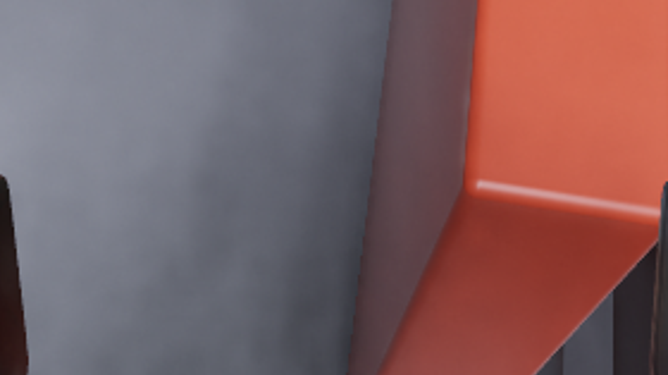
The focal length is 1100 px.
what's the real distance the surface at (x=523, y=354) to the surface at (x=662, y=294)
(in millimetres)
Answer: ~173 mm
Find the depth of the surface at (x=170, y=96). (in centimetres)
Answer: ~47.3 cm
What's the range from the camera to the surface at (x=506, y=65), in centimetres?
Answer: ~20.5 cm
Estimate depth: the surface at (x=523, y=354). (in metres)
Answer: ~0.270 m
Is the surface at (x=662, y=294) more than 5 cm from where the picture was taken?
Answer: yep
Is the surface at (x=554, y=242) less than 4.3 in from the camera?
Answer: nope
